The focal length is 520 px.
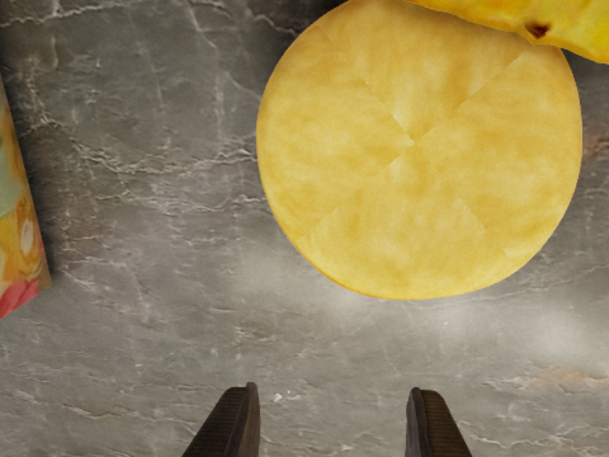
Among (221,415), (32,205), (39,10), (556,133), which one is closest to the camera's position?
(221,415)

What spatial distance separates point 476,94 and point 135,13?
0.425ft

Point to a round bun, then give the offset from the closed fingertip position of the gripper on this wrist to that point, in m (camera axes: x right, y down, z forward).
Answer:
(377, 147), offset (0.016, -0.060, 0.046)

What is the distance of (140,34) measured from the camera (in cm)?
19.9

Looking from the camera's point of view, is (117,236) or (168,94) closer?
(168,94)

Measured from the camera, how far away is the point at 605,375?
21.6cm

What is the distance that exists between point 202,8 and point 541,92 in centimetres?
12.1

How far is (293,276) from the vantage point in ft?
0.750

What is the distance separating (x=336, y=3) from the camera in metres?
0.180

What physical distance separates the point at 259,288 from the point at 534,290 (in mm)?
116

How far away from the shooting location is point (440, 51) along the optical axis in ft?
0.465

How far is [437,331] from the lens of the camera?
0.737 ft

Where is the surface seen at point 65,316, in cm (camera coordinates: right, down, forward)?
(-11.8, 4.4, 26.7)

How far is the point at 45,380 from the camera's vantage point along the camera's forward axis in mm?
289

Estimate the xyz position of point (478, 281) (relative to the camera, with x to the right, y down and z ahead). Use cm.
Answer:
(5.0, 1.5, 14.8)

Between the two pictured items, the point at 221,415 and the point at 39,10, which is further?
the point at 39,10

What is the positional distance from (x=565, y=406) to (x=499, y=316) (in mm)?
55

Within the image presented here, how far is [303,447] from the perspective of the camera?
27.0 cm
